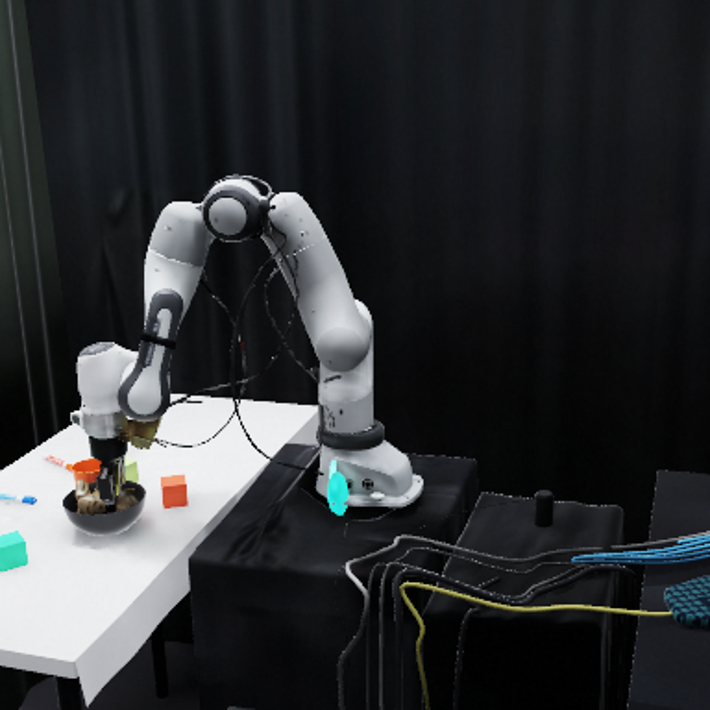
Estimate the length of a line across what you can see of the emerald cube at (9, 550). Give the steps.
Physical size ~ 6.9 cm
Endpoints: (5, 534), (14, 569)
Size in pixels = sqrt((14 - 5)**2 + (569 - 534)**2) = 36 px
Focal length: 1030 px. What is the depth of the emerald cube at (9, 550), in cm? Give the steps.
Distance = focal length * physical size / size in pixels = 1030 * 6.9 / 36 = 197.4 cm
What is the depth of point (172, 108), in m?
2.910
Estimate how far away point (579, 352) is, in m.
2.768
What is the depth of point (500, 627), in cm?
184.0
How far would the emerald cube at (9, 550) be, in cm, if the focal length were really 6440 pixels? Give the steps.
Distance = focal length * physical size / size in pixels = 6440 * 6.9 / 36 = 1234.3 cm
